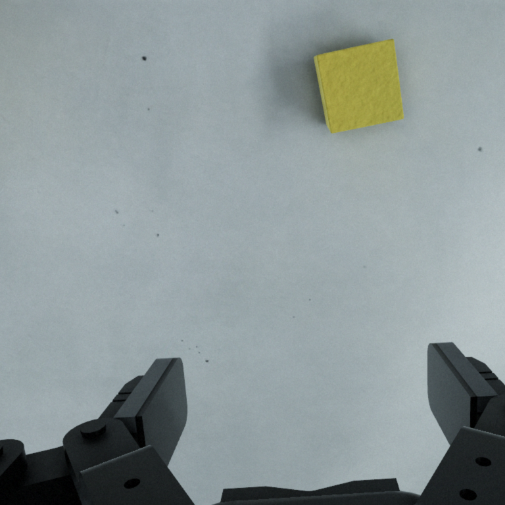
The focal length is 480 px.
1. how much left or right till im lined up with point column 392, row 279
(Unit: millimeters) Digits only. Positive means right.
54
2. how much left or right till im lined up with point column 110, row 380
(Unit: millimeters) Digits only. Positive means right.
-124
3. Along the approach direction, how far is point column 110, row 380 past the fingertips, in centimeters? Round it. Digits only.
15
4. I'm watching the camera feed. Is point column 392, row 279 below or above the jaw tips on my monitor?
above
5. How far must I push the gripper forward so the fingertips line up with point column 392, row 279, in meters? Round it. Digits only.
0.14
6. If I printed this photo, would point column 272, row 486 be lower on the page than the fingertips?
yes
